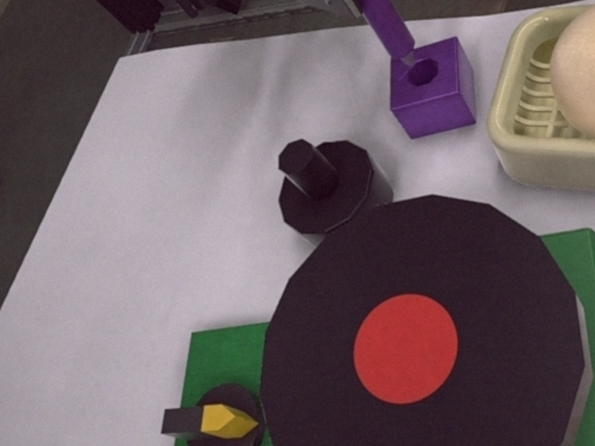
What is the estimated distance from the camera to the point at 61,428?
417mm

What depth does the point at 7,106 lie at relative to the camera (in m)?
1.953

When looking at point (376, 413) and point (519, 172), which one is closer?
point (376, 413)

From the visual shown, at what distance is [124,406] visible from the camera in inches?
15.70

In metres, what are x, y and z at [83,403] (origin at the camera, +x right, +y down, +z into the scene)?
(-0.132, 0.112, 0.417)

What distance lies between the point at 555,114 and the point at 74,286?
33.9cm

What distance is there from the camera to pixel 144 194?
478 mm

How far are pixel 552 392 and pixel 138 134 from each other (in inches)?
16.11

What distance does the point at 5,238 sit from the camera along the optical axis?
1656 mm

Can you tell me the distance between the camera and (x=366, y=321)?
0.208m

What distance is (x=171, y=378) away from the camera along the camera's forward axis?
1.278 feet

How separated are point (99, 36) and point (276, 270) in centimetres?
166.8

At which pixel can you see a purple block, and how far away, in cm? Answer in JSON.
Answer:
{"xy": [438, 80], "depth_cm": 34.1}

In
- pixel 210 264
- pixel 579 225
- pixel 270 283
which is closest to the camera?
pixel 579 225

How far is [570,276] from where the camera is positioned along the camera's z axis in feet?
0.754

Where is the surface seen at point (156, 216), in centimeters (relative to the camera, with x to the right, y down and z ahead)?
(-9.7, -0.4, 46.0)

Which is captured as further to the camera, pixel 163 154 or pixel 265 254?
pixel 163 154

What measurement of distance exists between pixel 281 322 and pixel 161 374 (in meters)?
0.193
